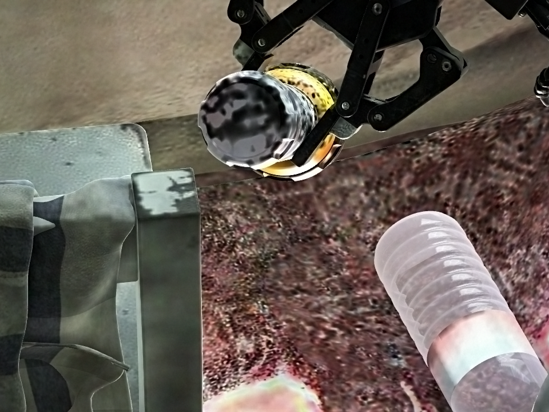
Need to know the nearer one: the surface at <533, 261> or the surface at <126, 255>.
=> surface at <126, 255>
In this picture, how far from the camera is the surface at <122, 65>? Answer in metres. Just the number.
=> 1.79
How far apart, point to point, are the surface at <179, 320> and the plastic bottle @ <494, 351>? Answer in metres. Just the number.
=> 0.41
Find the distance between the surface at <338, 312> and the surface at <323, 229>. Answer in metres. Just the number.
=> 0.07
